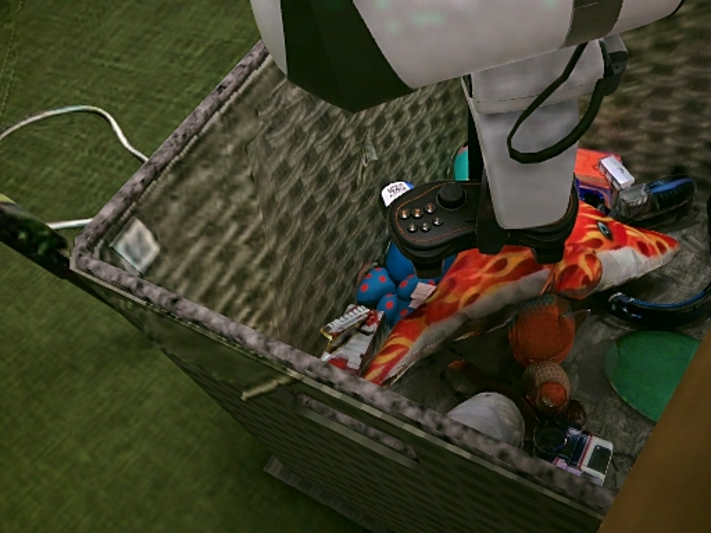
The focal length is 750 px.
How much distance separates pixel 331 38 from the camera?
0.856 ft

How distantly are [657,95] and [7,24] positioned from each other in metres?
1.128

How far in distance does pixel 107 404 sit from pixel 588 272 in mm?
502

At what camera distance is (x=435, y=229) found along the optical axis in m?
0.541

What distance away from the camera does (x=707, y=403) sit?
99 mm

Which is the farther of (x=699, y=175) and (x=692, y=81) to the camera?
(x=699, y=175)

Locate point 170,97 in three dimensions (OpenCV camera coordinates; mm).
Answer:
(-274, -250, 1112)

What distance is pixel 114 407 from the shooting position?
78.5cm

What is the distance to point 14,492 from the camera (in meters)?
0.743

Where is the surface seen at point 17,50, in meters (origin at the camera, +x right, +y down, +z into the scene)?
(-0.574, -0.366, 1.274)

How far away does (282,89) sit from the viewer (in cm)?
58.7

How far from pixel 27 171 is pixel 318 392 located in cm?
84.1

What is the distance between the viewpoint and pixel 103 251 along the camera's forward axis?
0.479 meters

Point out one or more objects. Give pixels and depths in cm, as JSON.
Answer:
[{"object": "headphones", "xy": [618, 306], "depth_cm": 71.9}, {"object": "stuffed animal", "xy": [542, 347], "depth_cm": 66.8}, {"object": "black gamepad", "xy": [436, 214], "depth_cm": 54.6}]

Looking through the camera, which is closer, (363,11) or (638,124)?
(363,11)

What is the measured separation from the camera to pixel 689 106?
0.721m

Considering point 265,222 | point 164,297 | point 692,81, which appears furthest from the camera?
point 692,81

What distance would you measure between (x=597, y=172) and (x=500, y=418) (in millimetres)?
302
